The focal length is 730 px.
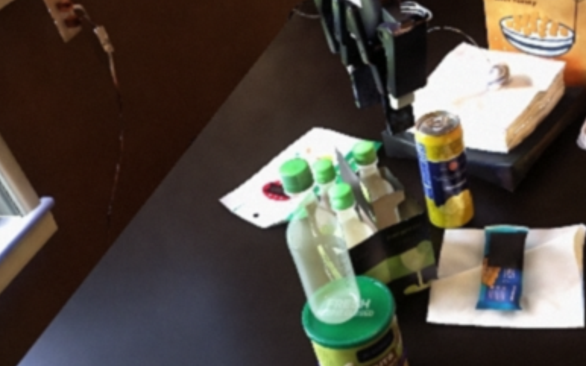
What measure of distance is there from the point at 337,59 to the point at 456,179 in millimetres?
575

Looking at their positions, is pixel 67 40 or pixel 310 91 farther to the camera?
pixel 67 40

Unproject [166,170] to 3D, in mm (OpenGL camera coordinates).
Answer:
(-363, 34, -2135)

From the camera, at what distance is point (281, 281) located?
0.920 m

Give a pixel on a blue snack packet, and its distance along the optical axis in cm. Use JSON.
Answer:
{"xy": [506, 246], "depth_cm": 83.2}

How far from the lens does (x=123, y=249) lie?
1064 mm

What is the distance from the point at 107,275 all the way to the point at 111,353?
0.155 meters

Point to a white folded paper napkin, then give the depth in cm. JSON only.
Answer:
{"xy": [541, 281], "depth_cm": 79.9}

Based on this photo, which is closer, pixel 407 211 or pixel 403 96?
pixel 403 96

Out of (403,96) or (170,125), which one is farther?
(170,125)

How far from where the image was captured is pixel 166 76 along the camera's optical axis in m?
2.135

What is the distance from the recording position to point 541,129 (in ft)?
3.237

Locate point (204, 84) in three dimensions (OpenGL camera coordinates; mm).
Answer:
(-274, 306, -2312)

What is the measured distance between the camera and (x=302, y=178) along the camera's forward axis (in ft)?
1.892

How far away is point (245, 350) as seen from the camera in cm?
84.1

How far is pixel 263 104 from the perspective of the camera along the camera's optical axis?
131.8 centimetres

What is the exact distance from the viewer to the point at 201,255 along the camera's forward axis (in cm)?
100.6

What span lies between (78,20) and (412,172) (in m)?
1.057

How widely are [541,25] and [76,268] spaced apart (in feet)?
4.099
